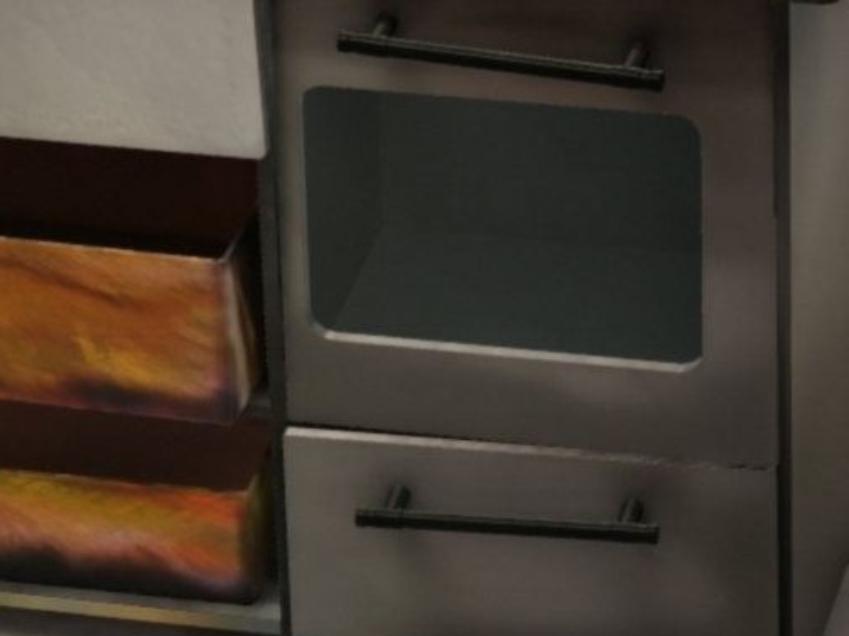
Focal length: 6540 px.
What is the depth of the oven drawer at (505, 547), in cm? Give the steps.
Real size ≈ 33.4 cm
Endpoints: (286, 529), (778, 571)
Size in the image = √((778 − 286)² + (571 − 529)²) = 494 px
Distance = focal length × real size / size in the image = 6540 × 33.4 / 494 = 442.2 cm
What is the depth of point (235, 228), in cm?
460.3
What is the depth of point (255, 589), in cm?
450.3
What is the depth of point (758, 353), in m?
4.274
